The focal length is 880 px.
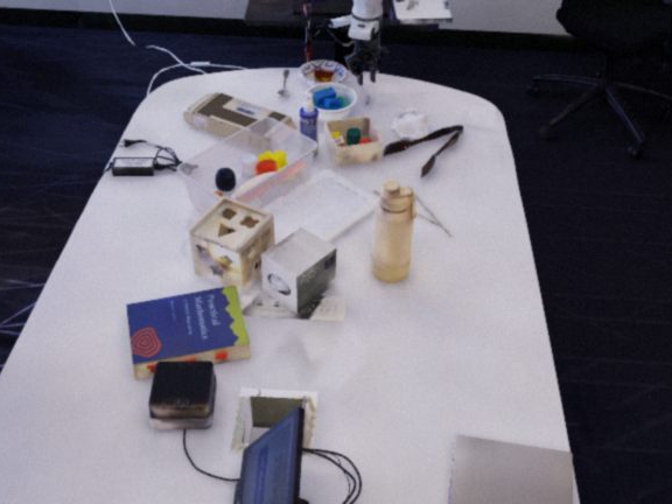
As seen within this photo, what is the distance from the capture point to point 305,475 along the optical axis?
1.675 meters

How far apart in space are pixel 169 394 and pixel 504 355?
2.353ft

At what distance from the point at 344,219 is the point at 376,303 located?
290 millimetres

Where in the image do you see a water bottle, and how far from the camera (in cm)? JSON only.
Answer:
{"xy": [385, 230], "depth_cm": 195.6}

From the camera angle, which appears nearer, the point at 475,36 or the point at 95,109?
the point at 95,109

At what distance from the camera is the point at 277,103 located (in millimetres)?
2624

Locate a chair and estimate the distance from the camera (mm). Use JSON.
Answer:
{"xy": [648, 37], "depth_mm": 3550}

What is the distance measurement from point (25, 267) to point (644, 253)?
2.277 m

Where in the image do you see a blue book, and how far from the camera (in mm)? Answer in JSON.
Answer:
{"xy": [201, 314], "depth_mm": 1922}

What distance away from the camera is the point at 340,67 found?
8.915 ft

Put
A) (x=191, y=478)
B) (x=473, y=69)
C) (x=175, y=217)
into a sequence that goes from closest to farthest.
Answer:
(x=191, y=478)
(x=175, y=217)
(x=473, y=69)

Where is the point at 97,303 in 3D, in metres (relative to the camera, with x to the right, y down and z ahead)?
(-0.541, 0.118, 2.004)

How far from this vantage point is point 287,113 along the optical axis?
8.476 ft

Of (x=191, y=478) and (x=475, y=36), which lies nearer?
(x=191, y=478)

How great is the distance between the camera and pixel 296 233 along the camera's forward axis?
6.614ft

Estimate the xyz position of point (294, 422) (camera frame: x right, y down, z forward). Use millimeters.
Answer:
(-73, 301, 1545)

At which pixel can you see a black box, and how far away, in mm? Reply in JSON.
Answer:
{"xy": [194, 394], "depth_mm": 1727}

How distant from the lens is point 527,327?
6.441 ft

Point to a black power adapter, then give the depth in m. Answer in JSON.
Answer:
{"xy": [117, 166], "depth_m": 2.337}

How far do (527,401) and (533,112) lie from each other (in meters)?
2.402

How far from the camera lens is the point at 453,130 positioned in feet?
8.267

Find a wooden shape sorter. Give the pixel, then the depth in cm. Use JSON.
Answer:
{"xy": [239, 230], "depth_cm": 199.7}

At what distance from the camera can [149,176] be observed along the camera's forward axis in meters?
2.353
